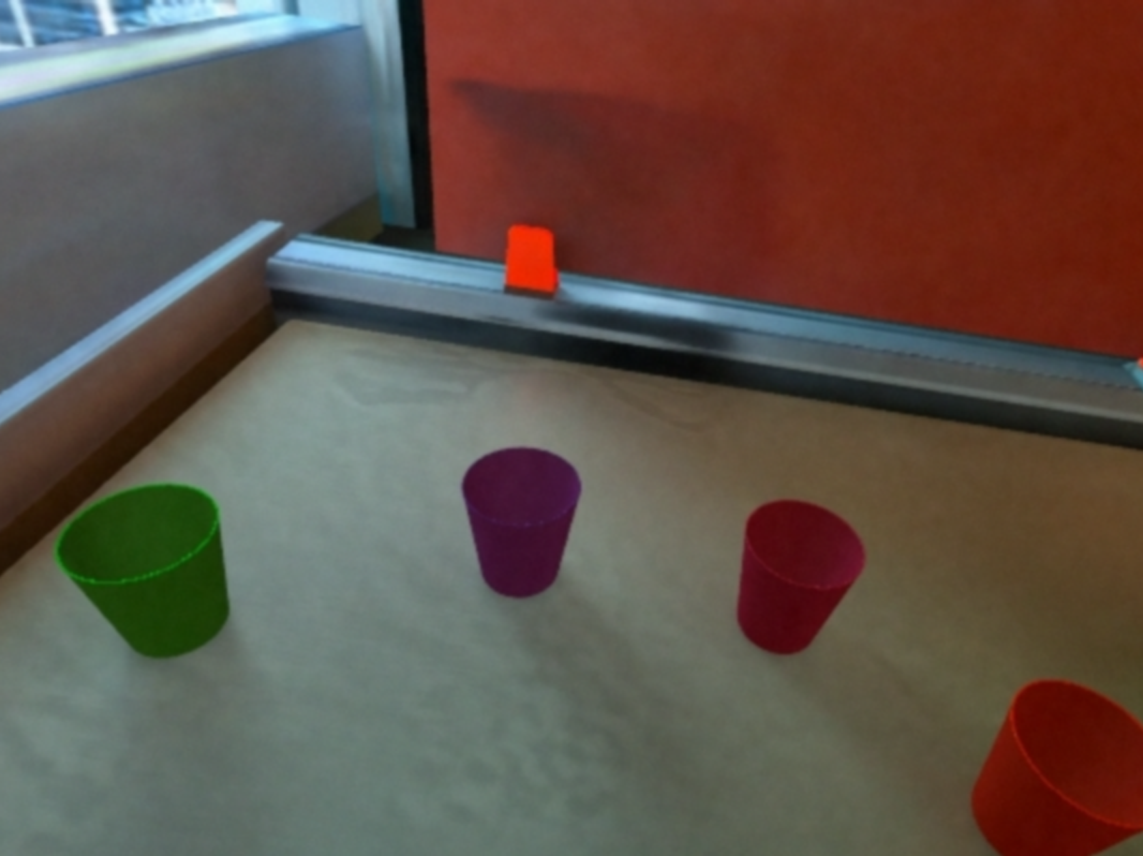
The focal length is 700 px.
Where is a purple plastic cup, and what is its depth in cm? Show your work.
Position in the image: (530, 494)
Endpoints: (512, 448), (545, 589)
Apparent span = sqrt((545 - 512)^2 + (589 - 448)^2) = 145 px
Physical span: about 10.3 cm
Distance = focal length * physical span / apparent span = 700 * 10.3 / 145 = 49.7 cm
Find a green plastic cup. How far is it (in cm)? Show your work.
Position in the image: (121, 550)
Endpoints: (105, 497), (220, 628)
Apparent span = sqrt((220 - 105)^2 + (628 - 497)^2) = 174 px
Physical span: about 10.4 cm
Distance = focal length * physical span / apparent span = 700 * 10.4 / 174 = 41.8 cm
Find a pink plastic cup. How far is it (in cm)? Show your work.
Position in the image: (803, 539)
Endpoints: (742, 632), (829, 510)
Apparent span = sqrt((829 - 742)^2 + (632 - 510)^2) = 150 px
Physical span: about 10.5 cm
Distance = focal length * physical span / apparent span = 700 * 10.5 / 150 = 49.0 cm
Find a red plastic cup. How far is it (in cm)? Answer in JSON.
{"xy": [1064, 764], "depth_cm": 41.4}
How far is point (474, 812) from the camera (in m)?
0.383
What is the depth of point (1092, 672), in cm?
50.7
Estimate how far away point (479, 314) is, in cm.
75.5
